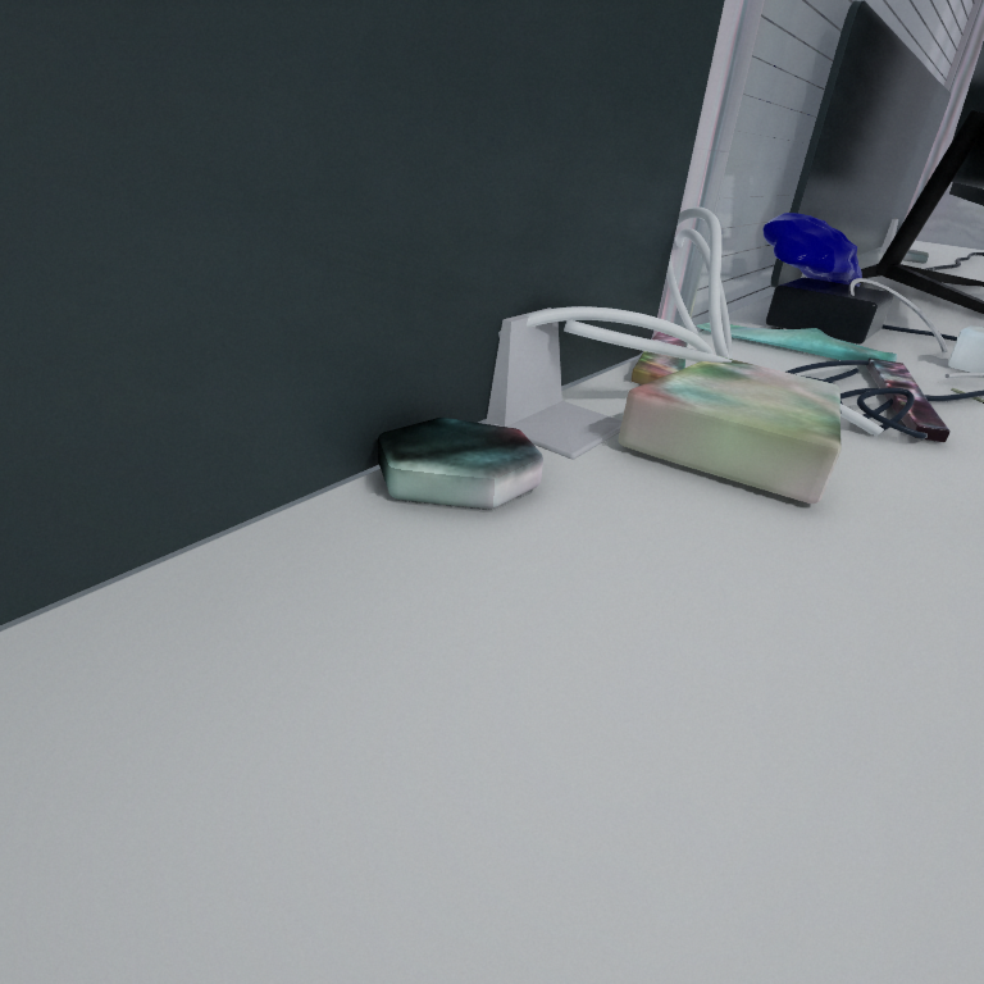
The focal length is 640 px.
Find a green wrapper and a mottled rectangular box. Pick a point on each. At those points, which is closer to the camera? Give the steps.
Green wrapper: pixel (810, 336), depth ≈ 48.8 cm
Mottled rectangular box: pixel (764, 450), depth ≈ 27.0 cm
Compare the depths: 27.0 < 48.8
Answer: mottled rectangular box
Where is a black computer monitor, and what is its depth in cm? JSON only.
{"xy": [970, 187], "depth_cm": 83.4}
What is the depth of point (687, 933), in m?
0.120
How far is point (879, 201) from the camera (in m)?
0.964
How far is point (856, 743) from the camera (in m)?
0.163
